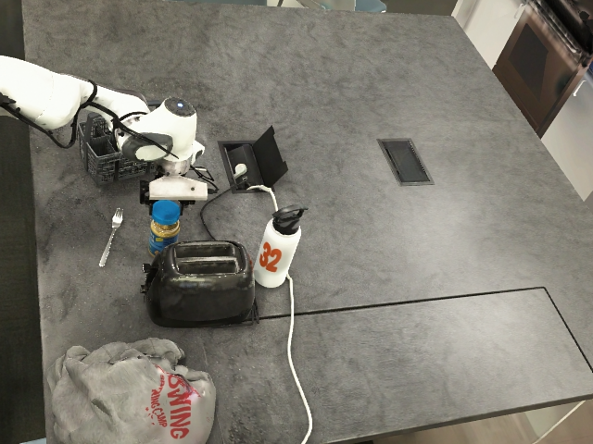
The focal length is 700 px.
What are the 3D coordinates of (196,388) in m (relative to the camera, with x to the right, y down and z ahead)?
(-0.225, 0.377, 1.584)

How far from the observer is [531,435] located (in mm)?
2183

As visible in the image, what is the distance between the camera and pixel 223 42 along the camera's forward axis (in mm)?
2598

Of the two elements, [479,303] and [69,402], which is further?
[479,303]

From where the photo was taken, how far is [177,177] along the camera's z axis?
163.0cm

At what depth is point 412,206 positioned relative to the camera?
2248 mm

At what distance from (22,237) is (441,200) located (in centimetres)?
178.3

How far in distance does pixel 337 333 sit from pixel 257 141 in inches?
28.58

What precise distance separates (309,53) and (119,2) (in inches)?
28.96

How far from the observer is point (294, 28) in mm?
2768

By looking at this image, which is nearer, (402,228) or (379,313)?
(379,313)

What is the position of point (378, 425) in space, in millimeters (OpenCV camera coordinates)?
(200, 496, 1712)

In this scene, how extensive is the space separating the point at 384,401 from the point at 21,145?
91.71 inches

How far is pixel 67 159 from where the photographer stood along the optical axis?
204.0 cm

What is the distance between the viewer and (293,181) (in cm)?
219.7

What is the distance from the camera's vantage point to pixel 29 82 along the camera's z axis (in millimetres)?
1288

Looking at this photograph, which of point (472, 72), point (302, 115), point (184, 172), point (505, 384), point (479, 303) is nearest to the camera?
point (184, 172)
